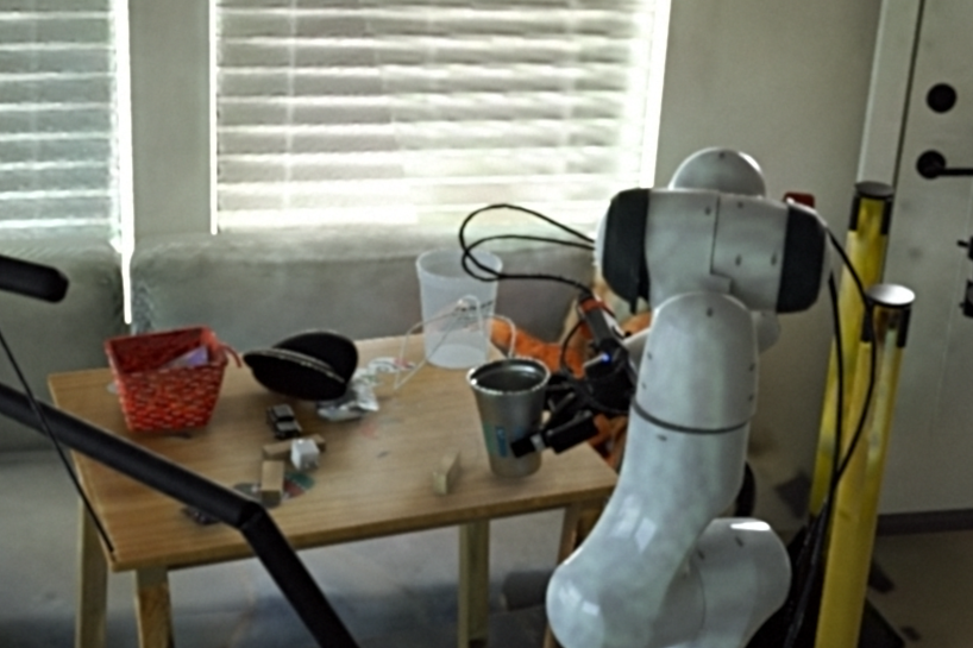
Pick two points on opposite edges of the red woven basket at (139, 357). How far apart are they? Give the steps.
Actual size ≈ 13.2 cm
Opposite edges: (117, 388), (224, 373)
Apparent size = √((224 − 117)² + (388 − 373)²) = 108 px
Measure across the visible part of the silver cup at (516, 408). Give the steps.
Actual size ≈ 14.3 cm
Opposite edges: (504, 359), (533, 474)
Apparent size = √((533 − 504)² + (474 − 359)²) = 119 px
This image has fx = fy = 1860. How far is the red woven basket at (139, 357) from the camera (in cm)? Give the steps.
Depth = focal length × actual size ÷ apparent size = 1860 × 13.2 ÷ 108 = 227.3 cm
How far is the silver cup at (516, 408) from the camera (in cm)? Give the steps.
Depth = focal length × actual size ÷ apparent size = 1860 × 14.3 ÷ 119 = 223.5 cm
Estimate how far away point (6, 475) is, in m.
3.149
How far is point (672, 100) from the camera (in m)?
3.586
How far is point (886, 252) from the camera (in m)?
3.820
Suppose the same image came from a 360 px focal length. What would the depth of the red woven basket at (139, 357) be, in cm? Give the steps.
Depth = focal length × actual size ÷ apparent size = 360 × 13.2 ÷ 108 = 44.0 cm
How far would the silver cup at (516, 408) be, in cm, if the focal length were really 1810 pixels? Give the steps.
Depth = focal length × actual size ÷ apparent size = 1810 × 14.3 ÷ 119 = 217.5 cm
